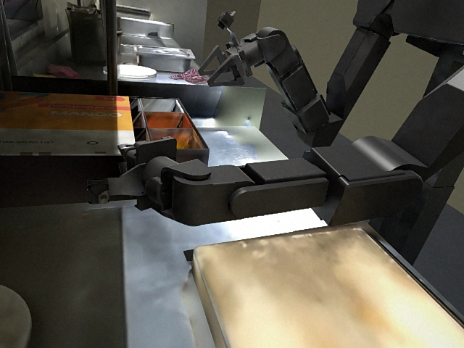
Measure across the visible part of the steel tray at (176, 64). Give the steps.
Actual span ~ 27.1 cm
Edge pixels: (137, 61), (190, 66)
Span in the image = sqrt((190 - 137)**2 + (66 - 61)**2) = 53 px
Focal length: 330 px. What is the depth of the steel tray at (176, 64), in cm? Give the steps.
Depth = focal length * actual span / span in the image = 330 * 27.1 / 53 = 168.7 cm
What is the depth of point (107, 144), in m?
0.569
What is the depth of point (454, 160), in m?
0.786
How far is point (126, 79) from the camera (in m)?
1.363
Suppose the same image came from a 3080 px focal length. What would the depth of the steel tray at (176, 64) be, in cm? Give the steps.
Depth = focal length * actual span / span in the image = 3080 * 27.1 / 53 = 1574.9 cm
